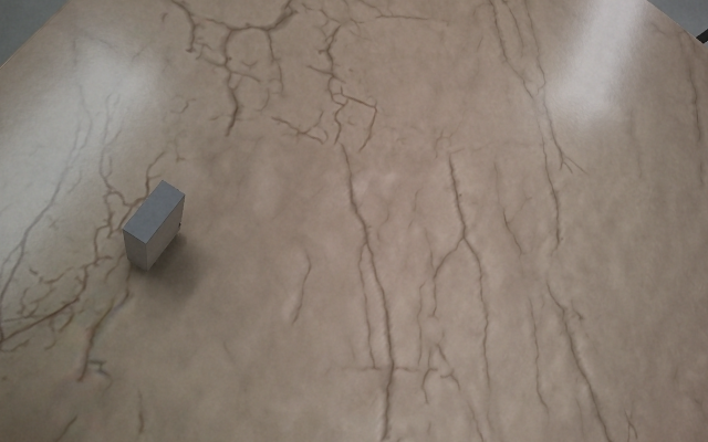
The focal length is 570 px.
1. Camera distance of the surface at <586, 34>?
41.8 cm
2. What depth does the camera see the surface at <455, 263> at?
32.4 cm
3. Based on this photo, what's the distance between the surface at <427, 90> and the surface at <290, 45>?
8.8 cm
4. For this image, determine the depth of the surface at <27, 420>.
23.6 cm
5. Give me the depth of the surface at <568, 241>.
35.4 cm
